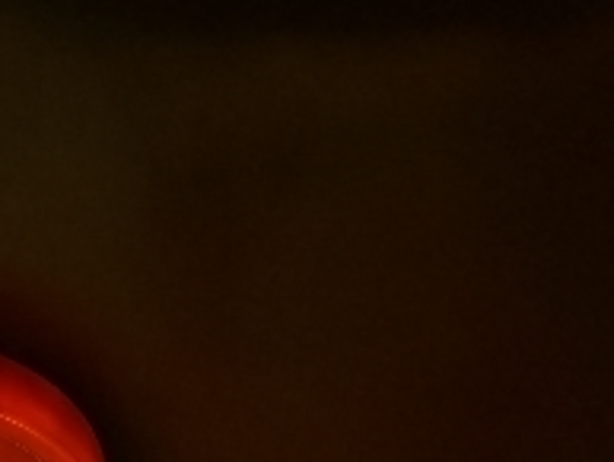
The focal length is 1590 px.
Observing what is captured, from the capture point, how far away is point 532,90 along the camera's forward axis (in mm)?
107

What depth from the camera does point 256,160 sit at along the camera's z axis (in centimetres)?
10.8

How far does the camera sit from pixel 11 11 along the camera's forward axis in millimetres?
98

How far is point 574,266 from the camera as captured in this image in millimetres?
117

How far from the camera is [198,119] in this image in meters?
0.105

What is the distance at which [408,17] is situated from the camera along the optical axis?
0.102 metres

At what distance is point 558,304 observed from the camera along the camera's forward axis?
11.9cm

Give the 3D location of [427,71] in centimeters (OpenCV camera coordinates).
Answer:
(0.8, -1.0, 10.5)

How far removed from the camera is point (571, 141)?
11.0cm

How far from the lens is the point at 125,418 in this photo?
4.78 inches
